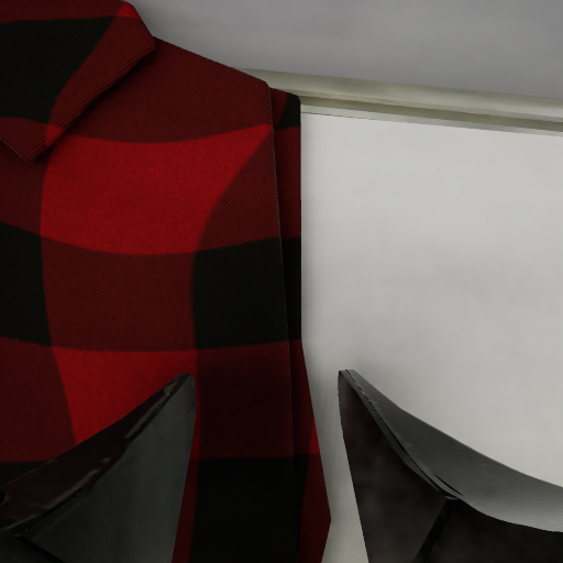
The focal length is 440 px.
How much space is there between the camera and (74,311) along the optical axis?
0.528ft

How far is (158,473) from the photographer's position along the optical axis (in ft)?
0.334

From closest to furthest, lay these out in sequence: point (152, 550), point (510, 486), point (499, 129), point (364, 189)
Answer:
1. point (510, 486)
2. point (152, 550)
3. point (364, 189)
4. point (499, 129)

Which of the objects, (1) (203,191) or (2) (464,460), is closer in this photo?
(2) (464,460)

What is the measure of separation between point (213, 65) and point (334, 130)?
0.054 m

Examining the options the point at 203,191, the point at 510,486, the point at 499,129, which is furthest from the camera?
the point at 499,129

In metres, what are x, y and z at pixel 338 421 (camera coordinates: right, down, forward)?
(0.022, 0.055, 0.172)

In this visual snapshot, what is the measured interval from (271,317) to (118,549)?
9.3 centimetres

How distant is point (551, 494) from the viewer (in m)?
0.058

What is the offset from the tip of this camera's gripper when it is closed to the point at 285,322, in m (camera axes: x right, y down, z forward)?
(0.007, -0.011, 0.029)

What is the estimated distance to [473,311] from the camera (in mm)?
173

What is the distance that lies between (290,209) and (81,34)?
3.99 inches

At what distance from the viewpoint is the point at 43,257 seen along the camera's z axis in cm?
16.4

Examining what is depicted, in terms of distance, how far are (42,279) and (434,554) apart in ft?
0.503

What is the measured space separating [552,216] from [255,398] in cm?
13.6

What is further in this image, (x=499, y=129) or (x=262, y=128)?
(x=499, y=129)

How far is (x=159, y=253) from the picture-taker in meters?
0.160

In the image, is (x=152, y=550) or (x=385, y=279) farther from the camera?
(x=385, y=279)

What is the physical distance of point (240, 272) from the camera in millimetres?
160

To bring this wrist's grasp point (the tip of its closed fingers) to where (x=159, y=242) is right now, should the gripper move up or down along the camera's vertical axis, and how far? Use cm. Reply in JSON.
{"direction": "up", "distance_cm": 4.0}

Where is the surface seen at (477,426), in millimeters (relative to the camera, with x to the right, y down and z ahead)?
(76, 56, 170)

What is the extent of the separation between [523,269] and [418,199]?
49 millimetres

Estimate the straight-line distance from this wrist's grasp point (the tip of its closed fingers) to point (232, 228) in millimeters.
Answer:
53

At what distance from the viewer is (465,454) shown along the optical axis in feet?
0.250

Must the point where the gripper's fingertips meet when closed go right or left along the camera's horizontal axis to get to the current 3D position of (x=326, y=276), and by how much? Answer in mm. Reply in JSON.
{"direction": "right", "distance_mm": 23}

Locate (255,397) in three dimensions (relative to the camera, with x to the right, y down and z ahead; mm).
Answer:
(-9, 42, 159)

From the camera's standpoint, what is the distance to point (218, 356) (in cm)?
15.9
